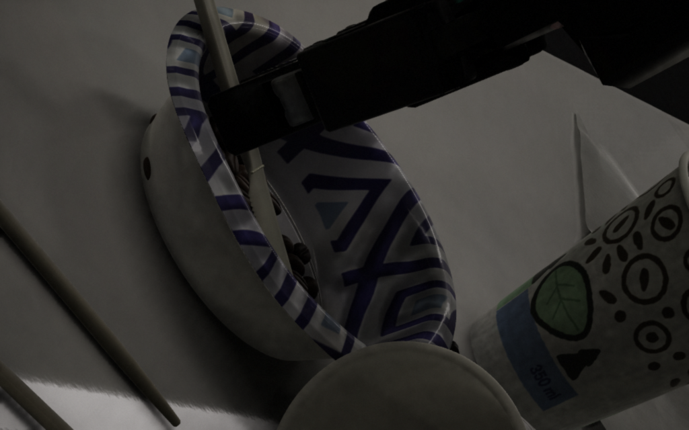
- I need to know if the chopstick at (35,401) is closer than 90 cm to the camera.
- Yes.
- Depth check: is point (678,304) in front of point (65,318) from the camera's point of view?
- No.
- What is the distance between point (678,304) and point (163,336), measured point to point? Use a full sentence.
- Between point (678,304) and point (163,336), the distance is 24.8 cm.
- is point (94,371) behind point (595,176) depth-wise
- No.
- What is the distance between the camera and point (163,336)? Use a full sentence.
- The distance between the lens and point (163,336) is 75.9 cm.
